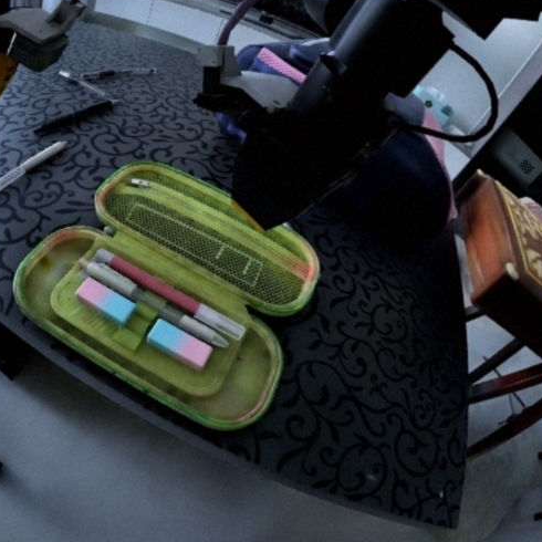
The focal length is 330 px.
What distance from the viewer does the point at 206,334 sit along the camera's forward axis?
25.1 centimetres

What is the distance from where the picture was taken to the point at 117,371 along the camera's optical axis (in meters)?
0.206

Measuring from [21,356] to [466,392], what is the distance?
76.1 cm

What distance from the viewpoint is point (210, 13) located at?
1.380 metres

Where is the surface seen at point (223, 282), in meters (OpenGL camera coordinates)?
(-0.040, -0.010, -0.282)

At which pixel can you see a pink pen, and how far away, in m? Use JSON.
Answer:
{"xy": [207, 316], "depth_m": 0.257}

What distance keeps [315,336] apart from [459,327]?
26.5cm

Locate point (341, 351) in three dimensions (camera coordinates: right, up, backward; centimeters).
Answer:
(7.2, -8.0, -32.5)

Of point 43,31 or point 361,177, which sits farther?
point 361,177

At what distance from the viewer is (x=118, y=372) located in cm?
20.6

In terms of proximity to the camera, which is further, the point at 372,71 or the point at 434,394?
the point at 434,394

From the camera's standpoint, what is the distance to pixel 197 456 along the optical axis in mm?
578

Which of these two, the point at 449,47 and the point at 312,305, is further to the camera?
the point at 312,305

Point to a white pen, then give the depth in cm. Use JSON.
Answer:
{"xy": [117, 279], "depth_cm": 24.7}

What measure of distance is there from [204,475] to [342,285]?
47.2 cm

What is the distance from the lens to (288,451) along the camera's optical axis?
9.54 inches

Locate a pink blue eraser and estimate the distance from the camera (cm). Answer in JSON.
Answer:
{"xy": [190, 347], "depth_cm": 23.7}

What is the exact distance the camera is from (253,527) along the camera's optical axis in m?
0.525

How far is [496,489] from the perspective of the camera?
781 mm

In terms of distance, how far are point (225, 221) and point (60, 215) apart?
0.171m
